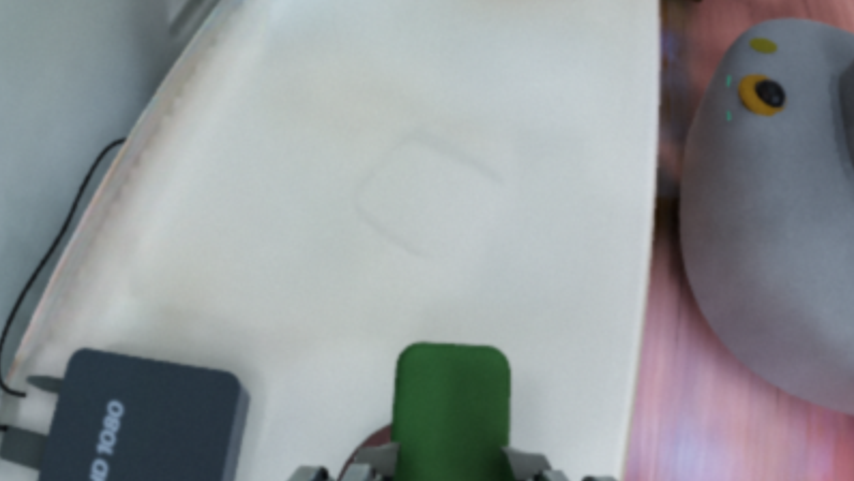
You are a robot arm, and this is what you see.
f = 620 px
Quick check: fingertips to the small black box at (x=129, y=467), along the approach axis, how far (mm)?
~36mm.
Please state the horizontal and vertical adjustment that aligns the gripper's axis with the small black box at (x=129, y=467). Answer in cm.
Left 15.3cm, down 2.7cm.
